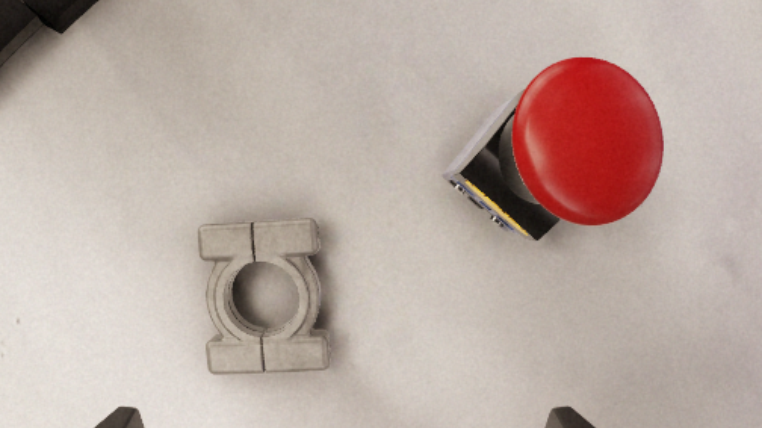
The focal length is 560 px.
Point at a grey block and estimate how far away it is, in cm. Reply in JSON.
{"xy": [294, 351], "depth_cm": 16.6}
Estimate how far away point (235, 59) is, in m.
0.19
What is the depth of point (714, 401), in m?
0.18
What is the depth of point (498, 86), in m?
0.19
